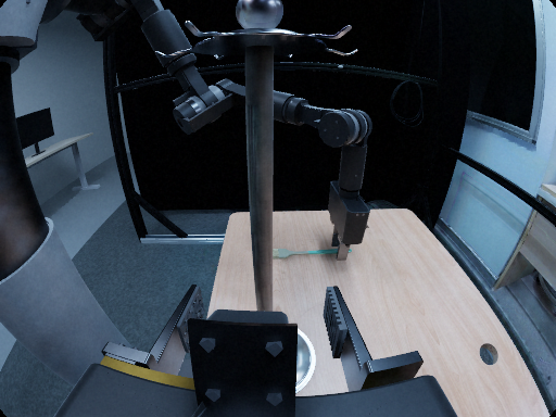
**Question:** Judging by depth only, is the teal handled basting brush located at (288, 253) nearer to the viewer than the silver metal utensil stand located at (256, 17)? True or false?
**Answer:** False.

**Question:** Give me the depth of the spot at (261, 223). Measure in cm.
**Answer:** 18.0

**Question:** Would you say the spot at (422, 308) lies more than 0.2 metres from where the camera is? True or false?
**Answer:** True.

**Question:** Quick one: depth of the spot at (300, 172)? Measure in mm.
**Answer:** 1684

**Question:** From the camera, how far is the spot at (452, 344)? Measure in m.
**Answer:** 0.293

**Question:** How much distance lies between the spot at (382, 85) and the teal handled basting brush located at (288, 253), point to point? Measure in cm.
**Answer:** 147.0

